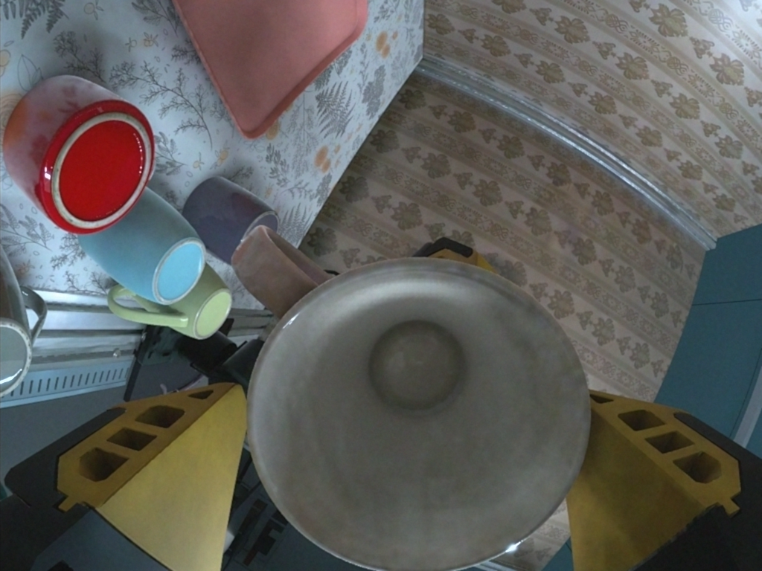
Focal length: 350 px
Q: For a straight-on approach to point (307, 407), what lateral and vertical repositioning does the gripper need first? Use centimetres.
A: left by 3.0 cm, down by 1.1 cm
Q: Which way and how far, on each of its three axes, should the hand travel to reach the red mug seen at (68, 177)? Use centimetres.
A: left by 17.3 cm, up by 6.5 cm, forward by 6.3 cm
Q: How should the TCP move vertically in its camera image, up or down, to point straight at the light pink mug seen at (359, 408)?
A: down
